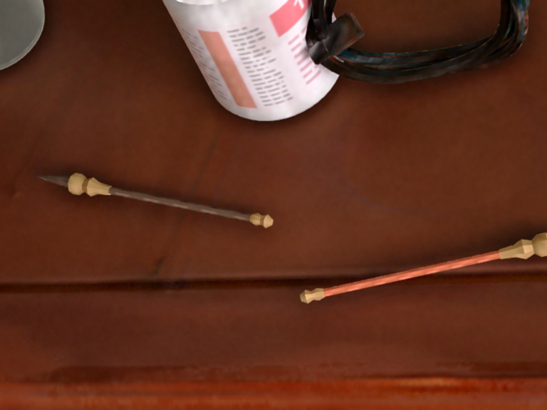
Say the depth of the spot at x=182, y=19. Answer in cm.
53.0 centimeters.
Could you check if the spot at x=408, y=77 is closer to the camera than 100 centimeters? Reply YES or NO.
YES.
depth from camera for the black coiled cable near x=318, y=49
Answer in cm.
54.1 centimeters.
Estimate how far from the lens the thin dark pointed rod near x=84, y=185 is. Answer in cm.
57.5 centimeters.
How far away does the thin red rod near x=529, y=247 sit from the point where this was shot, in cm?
50.9 centimeters.
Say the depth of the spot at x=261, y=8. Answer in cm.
52.0 centimeters.
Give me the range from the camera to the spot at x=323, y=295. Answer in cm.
52.4 centimeters.
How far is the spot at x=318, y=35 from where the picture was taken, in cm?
54.9 centimeters.
